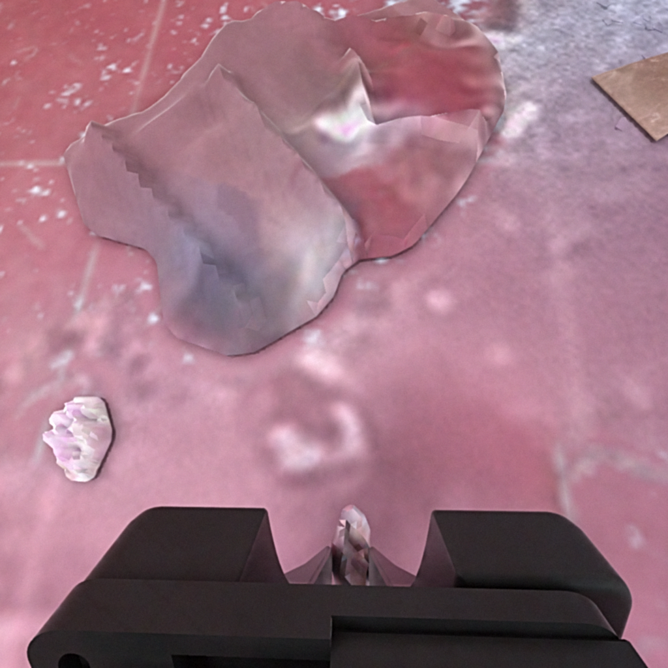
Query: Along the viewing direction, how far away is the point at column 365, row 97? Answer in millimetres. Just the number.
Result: 235
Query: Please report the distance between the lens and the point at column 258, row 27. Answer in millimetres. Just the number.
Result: 256
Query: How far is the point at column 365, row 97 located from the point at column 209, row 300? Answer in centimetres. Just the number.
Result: 19.0
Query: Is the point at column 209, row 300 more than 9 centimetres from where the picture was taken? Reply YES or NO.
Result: YES
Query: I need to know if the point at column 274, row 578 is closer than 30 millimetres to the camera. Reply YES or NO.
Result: NO
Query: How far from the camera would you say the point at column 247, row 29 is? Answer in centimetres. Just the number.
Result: 25.8
